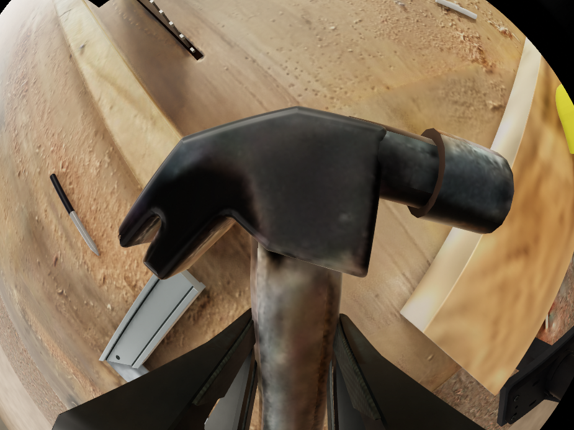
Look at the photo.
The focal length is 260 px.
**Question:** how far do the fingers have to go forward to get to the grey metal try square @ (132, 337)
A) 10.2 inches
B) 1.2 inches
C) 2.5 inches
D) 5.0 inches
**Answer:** C

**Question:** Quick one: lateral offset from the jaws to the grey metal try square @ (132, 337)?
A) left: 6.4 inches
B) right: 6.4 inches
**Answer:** A

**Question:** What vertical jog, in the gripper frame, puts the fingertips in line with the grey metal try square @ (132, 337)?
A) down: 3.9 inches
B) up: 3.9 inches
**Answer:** A

